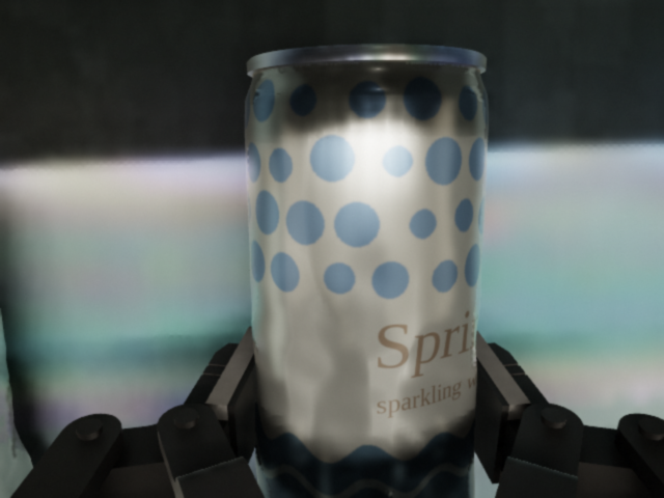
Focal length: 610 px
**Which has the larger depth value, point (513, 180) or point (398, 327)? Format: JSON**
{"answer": "point (513, 180)"}

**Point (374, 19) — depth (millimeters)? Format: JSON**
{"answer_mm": 177}

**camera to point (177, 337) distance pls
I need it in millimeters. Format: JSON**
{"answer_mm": 205}

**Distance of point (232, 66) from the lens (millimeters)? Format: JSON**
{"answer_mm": 180}

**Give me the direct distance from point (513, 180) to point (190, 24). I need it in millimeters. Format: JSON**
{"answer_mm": 108}

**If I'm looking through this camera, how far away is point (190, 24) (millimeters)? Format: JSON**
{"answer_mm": 176}

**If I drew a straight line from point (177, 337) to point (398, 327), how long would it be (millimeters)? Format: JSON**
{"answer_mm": 110}

